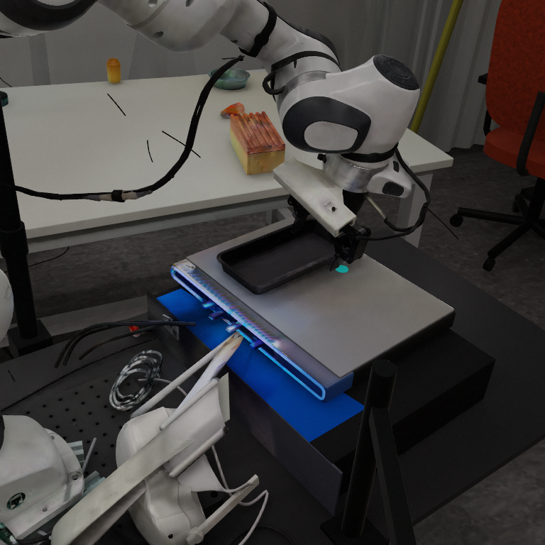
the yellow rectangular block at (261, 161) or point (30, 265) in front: The yellow rectangular block at (261, 161).
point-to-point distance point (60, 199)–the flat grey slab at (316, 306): 0.425 metres.
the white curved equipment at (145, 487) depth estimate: 0.838 metres.
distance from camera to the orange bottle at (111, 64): 2.190 metres.
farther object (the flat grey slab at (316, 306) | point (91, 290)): Point (91, 290).
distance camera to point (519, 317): 1.341 metres.
